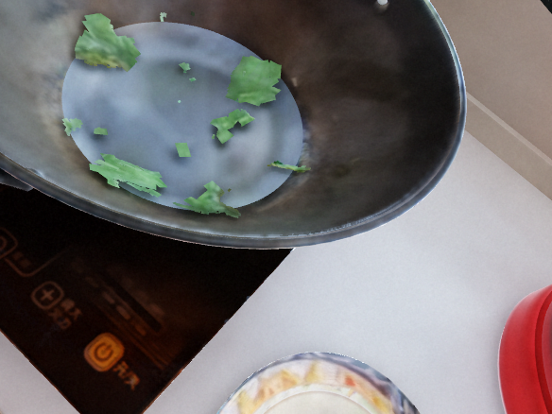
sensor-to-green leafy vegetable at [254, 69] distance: 41 cm.
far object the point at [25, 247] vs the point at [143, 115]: The point at [143, 115].
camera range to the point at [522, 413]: 37 cm.
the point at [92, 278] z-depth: 28 cm.
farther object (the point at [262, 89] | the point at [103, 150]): The point at [262, 89].
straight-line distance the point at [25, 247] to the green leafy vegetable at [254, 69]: 25 cm.
